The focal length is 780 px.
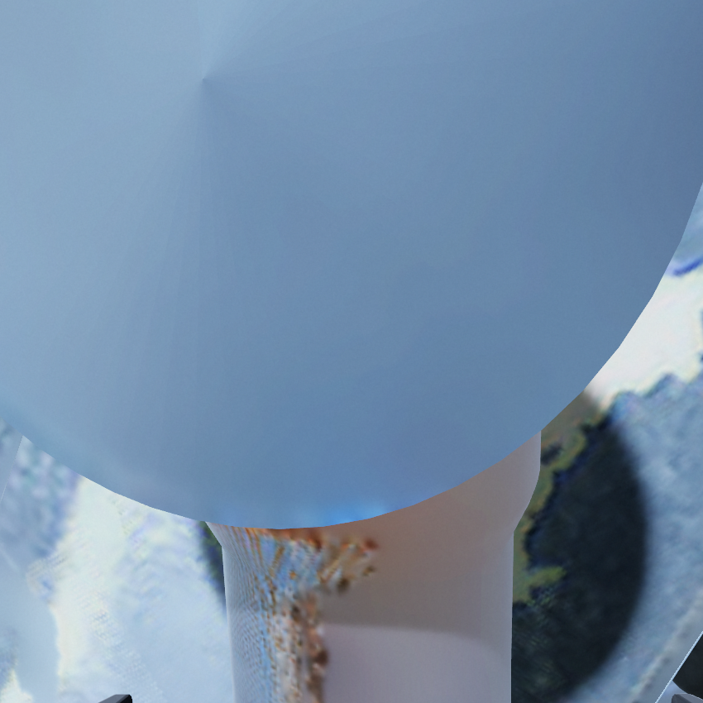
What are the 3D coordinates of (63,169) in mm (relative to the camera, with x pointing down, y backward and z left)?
(-24, -105, 38)

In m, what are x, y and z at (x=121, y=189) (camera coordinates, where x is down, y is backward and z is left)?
(-0.021, -0.103, 0.030)

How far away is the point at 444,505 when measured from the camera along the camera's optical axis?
128 mm

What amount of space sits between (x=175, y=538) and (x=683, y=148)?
0.185m

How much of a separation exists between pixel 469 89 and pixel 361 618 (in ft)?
0.304

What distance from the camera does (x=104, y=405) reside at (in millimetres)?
112

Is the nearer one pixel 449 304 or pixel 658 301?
pixel 449 304

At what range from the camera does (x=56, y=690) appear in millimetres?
253

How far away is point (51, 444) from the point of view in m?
0.116

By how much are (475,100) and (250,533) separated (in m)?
0.084

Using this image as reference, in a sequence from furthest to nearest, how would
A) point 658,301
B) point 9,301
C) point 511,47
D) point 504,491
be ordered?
point 658,301
point 504,491
point 9,301
point 511,47

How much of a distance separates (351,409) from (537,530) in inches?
4.31

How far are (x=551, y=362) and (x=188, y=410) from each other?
4.9 centimetres

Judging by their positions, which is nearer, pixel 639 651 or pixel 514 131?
pixel 514 131

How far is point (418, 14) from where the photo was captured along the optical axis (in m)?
0.087

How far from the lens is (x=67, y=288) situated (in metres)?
0.109

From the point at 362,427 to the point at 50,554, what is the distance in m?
0.180

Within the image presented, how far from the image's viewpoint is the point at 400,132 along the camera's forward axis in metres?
0.090

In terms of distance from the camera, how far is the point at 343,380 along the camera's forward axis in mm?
99

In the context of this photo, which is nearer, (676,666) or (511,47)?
(511,47)

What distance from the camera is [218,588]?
22.5cm

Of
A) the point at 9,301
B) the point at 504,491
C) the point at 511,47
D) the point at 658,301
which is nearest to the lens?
the point at 511,47

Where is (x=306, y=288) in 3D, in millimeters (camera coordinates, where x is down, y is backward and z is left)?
(-8, -98, 6)
